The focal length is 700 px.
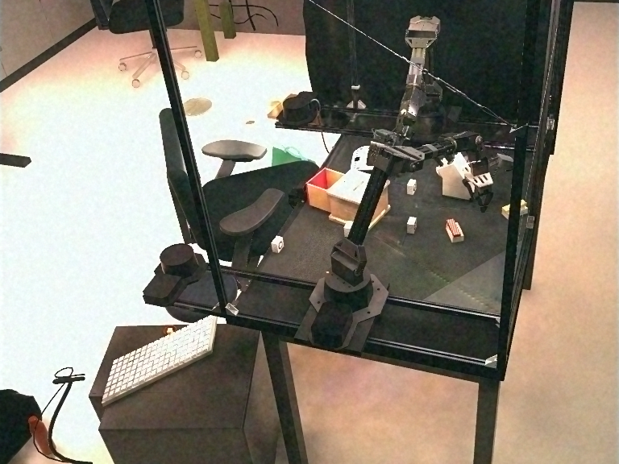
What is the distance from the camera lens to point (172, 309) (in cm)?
244.4

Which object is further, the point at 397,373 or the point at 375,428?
the point at 397,373

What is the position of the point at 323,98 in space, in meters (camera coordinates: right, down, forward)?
(0.058, -0.551, 2.885)

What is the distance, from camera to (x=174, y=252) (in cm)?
208.5

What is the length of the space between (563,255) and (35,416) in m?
2.298

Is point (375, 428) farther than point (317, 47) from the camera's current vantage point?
No

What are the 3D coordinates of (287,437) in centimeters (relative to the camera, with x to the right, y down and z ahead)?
(-7.2, 66.6, 227.0)

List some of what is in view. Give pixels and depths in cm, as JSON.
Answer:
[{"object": "keyboard", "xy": [151, 364], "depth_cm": 215.7}]

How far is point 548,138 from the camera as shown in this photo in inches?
97.36

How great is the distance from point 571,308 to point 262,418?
1.413 metres

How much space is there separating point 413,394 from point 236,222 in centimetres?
92.5

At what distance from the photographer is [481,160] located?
2.016 meters

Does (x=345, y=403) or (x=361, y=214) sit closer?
(x=361, y=214)

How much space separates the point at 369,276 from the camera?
6.133 ft

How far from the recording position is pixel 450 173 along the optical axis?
223.7 centimetres

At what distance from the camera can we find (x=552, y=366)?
2.655 m

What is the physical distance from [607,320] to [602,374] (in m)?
0.294

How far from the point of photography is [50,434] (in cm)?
231.6
